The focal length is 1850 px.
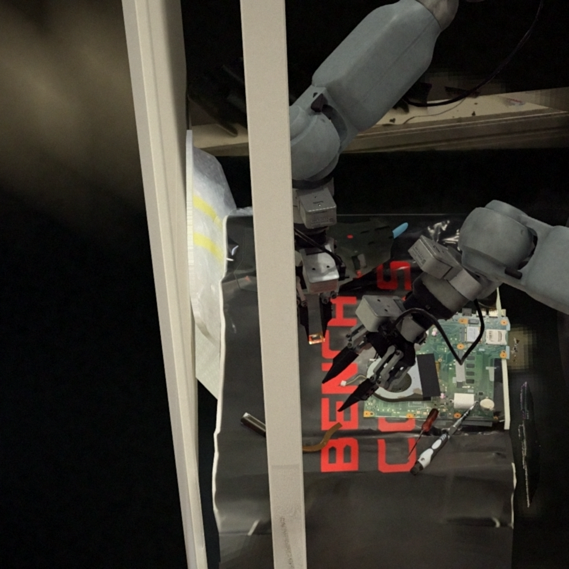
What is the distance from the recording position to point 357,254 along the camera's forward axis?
108.97 inches

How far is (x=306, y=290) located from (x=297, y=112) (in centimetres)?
35.8

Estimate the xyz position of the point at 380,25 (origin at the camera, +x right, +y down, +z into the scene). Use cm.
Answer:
(12.9, -34.7, 248.3)

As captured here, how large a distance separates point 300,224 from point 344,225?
12.68 inches

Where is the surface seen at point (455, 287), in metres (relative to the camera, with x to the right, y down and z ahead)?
(0.221, 0.003, 2.389)

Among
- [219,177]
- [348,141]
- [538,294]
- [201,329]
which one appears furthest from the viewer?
[219,177]

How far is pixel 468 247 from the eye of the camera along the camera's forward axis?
2380 millimetres

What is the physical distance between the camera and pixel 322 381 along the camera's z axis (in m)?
2.49

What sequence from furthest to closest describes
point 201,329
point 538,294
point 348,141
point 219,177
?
point 219,177, point 201,329, point 348,141, point 538,294

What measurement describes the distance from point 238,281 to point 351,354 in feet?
1.11

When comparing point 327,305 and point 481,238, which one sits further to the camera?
point 327,305

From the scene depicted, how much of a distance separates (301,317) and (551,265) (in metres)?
0.42

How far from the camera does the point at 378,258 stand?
2.75 metres

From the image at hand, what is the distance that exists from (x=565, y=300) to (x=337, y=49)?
48.0 cm

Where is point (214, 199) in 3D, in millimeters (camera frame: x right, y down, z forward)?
(-110, -134, 2916)

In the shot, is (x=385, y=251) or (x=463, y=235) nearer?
(x=463, y=235)

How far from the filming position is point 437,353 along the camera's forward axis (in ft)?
8.68

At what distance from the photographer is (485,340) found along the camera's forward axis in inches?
104.67

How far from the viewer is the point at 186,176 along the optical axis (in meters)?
2.79

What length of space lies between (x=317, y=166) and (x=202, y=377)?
0.46 m

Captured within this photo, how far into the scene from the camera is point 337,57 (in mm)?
2494

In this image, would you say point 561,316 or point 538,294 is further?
point 561,316

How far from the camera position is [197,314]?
2.70 metres
